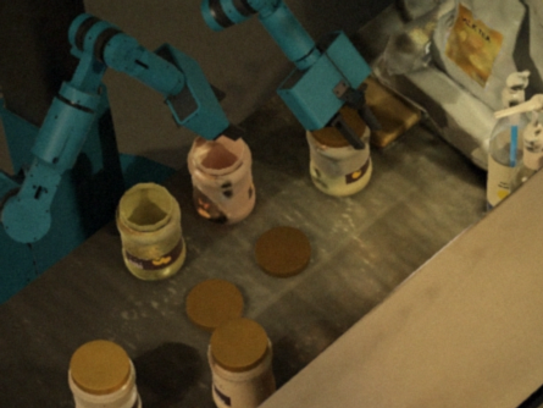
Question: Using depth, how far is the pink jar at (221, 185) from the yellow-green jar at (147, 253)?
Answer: 0.16 metres

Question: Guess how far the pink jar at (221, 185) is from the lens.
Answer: 4.54 metres

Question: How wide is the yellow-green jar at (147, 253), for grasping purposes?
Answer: 0.10 metres

